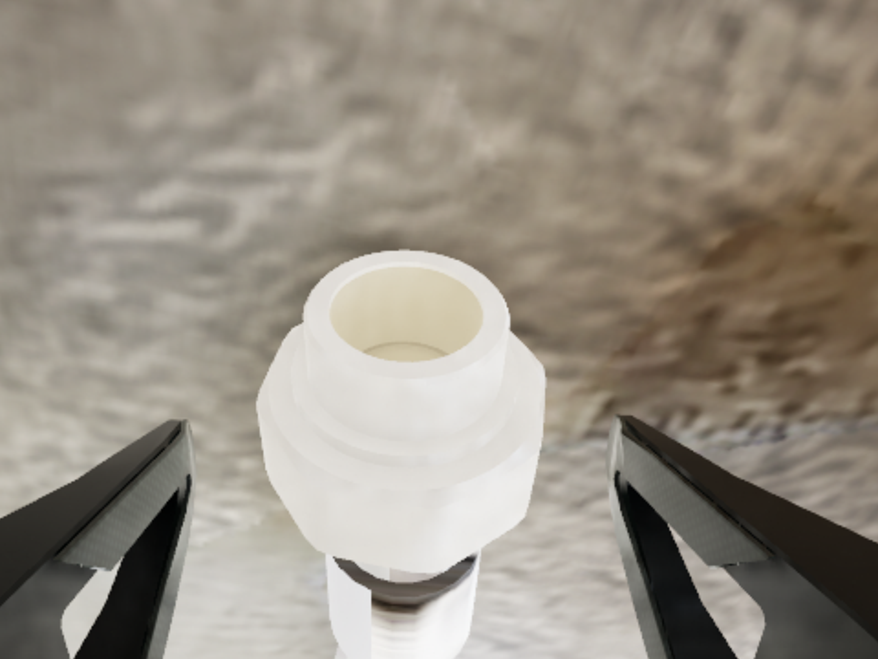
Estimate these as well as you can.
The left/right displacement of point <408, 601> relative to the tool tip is 0.2cm right.
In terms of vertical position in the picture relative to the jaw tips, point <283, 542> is further down.
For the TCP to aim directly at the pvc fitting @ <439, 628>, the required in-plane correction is 1.1cm right and 7.3cm down.
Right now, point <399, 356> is 2.6cm from the gripper tips.
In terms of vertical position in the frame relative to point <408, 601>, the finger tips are further up.
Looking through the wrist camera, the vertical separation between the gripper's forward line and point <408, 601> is 5.6cm down.
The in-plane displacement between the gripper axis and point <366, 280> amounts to 0.8cm left and 2.9cm up.
